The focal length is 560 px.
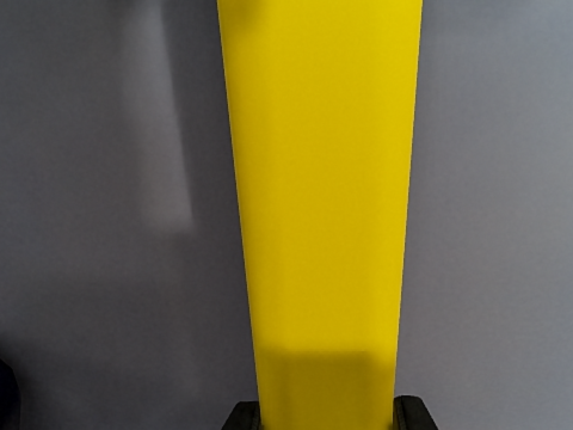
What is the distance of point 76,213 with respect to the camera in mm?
109

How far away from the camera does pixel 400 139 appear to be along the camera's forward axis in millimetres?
60

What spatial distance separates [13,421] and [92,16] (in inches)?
3.80

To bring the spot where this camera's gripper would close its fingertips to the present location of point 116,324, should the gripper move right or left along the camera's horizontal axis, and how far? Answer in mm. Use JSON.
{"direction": "left", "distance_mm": 45}

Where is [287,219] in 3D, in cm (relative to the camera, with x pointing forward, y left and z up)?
(6.5, 0.0, 0.0)

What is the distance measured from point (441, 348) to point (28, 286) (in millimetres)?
89

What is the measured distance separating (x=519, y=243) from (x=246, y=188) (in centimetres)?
6.5

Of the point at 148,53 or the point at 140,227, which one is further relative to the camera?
the point at 140,227

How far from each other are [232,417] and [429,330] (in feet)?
0.16

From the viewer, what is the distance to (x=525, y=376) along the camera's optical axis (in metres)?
0.13

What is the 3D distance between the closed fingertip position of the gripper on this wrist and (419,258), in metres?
0.04

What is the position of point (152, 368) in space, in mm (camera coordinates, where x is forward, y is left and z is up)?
(133, 31, -36)

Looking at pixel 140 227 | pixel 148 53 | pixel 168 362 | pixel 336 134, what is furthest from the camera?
pixel 168 362

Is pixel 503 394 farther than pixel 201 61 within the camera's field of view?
Yes

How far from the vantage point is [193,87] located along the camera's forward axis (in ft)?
0.30

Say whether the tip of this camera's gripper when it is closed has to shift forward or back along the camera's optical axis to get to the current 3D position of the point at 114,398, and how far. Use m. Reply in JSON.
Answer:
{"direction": "forward", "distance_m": 0.040}

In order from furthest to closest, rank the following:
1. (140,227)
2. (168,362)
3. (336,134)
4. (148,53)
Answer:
(168,362) > (140,227) > (148,53) > (336,134)

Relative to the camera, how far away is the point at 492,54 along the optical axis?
86mm

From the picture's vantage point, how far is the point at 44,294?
121 millimetres

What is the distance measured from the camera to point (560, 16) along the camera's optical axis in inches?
3.21

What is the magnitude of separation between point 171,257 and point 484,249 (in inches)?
2.42

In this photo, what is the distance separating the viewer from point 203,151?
9.9cm

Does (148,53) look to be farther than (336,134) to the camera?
Yes

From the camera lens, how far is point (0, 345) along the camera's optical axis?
0.13 m

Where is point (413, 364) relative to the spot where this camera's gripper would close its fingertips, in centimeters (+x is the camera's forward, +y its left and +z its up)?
(2.7, -2.2, 0.2)

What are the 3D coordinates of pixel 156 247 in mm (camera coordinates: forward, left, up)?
(112, 25, -6)

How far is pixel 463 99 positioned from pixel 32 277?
0.300 ft
